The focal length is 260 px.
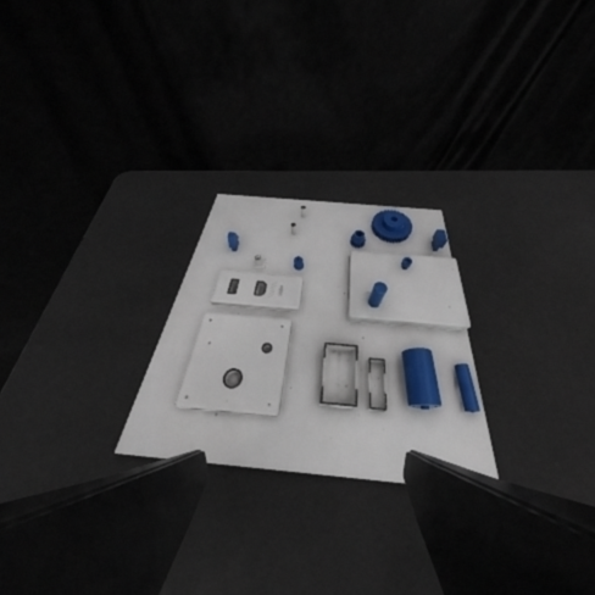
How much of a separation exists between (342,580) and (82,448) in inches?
11.08

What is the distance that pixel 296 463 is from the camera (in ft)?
0.88

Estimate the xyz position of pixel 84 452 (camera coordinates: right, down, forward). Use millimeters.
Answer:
(-215, 157, 292)

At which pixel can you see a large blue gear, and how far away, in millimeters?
(387, 226), 387 millimeters

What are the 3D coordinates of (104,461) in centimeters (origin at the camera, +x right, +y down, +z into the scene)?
(-19.2, 16.4, 28.7)

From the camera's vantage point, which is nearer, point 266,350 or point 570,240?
point 266,350

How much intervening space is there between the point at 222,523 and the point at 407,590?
17.1 centimetres

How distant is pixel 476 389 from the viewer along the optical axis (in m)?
0.29

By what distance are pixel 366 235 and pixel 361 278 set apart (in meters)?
0.09

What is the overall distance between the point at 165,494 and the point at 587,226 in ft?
2.09

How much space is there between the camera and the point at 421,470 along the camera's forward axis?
73 millimetres

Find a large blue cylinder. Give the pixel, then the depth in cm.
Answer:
[428,390], 26.0 cm

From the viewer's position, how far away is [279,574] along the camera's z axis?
0.24 meters

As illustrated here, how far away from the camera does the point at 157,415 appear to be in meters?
0.30

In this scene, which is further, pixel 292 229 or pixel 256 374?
pixel 292 229

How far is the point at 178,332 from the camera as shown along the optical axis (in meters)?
0.34

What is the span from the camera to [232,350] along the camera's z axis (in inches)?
12.50

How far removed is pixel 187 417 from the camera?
0.967 ft

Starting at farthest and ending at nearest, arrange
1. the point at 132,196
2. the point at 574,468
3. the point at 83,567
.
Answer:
the point at 132,196 → the point at 574,468 → the point at 83,567

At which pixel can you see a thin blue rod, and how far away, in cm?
(466, 396), 27.3 cm
